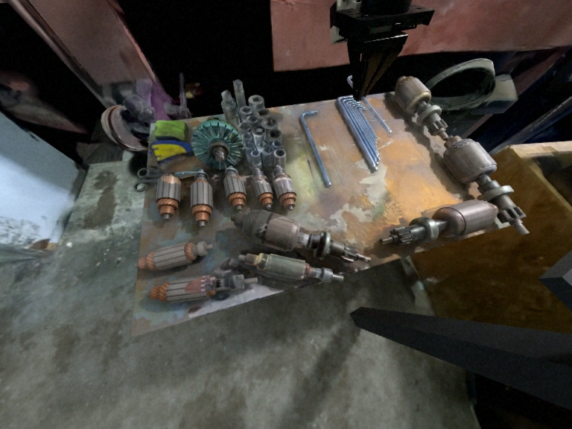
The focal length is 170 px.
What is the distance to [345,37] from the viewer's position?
0.215 metres

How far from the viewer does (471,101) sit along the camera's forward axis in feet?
1.910

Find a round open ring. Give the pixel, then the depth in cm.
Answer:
(472,74), 55.8 cm

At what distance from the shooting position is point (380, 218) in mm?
294

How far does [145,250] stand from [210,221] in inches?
3.87

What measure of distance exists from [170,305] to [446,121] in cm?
100.8

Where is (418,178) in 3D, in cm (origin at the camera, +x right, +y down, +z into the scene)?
(25.9, -7.0, 33.5)

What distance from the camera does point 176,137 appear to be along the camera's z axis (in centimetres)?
33.0

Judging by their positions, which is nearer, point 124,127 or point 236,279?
point 236,279

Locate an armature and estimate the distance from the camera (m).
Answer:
(450, 226), 0.255 m

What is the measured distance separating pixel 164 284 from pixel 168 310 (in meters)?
0.039

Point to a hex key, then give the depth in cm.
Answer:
[358, 138], 36.4 cm

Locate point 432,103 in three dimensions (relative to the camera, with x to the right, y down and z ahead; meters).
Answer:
(0.514, -0.391, 0.606)

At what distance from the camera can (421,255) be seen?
0.633 meters

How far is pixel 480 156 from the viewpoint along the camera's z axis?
0.975 feet

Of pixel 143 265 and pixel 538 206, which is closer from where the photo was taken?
pixel 143 265

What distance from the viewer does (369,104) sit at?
274mm

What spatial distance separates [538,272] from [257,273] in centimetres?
57.8

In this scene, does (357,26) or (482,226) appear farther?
(482,226)

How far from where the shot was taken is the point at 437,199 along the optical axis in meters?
0.316
